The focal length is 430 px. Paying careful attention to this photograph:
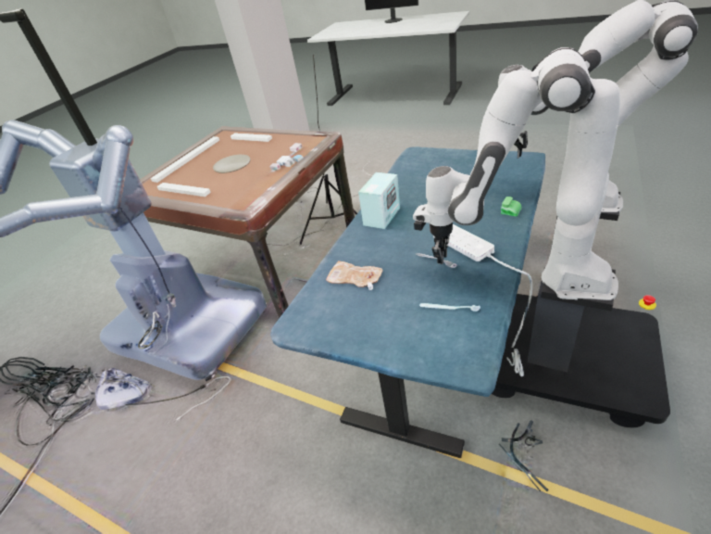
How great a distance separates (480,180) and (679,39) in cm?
71.0

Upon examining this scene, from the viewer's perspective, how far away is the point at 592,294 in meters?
1.36

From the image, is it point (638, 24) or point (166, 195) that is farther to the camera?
point (166, 195)

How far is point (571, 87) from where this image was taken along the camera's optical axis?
97.4cm

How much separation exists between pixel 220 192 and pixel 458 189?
1.43 metres

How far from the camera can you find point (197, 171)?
2.53 metres

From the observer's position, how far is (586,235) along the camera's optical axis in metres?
1.26

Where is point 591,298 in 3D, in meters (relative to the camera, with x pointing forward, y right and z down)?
(1.346, 0.730, 0.099)

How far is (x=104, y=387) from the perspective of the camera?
227.4cm

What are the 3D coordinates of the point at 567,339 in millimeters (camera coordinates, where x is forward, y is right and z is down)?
(1502, 732, 251)

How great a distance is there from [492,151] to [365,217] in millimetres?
782

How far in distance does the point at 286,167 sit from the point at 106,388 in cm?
150.1

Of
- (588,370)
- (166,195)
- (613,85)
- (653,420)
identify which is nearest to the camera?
(613,85)

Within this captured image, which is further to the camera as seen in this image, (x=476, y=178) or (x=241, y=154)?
(x=241, y=154)

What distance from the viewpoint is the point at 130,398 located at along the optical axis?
2.19m

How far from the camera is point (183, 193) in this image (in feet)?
7.63

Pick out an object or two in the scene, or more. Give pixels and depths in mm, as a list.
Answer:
- orange-brown package [353,274]: 1616 mm
- mahjong tiles [155,177]: 2495 mm
- white power strip [467,248]: 1617 mm
- turquoise product box [377,208]: 1789 mm

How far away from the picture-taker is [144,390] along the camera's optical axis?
7.267 ft
